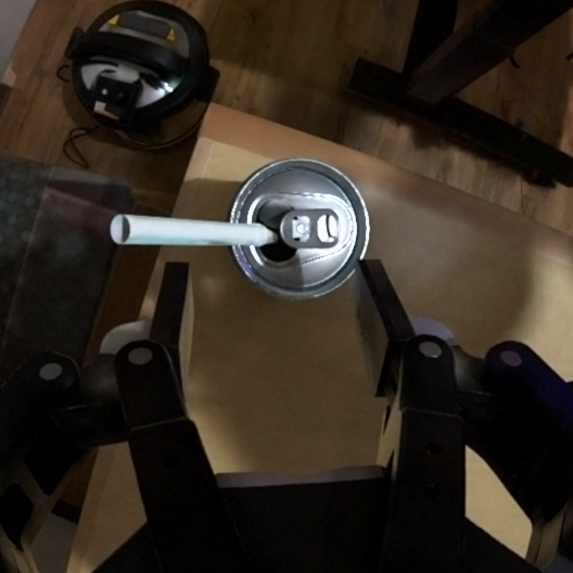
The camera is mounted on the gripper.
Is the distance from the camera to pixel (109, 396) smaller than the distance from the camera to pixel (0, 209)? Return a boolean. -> true
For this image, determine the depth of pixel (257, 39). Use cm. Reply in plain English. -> The distance between the lens and pixel (257, 39) is 98 cm.
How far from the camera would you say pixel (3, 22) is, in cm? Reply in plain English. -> Pixel (3, 22) lies at roughly 80 cm from the camera.
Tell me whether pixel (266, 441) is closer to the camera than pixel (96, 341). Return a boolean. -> true
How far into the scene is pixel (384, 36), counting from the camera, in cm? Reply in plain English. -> From where the picture was taken, pixel (384, 36) is about 101 cm away.
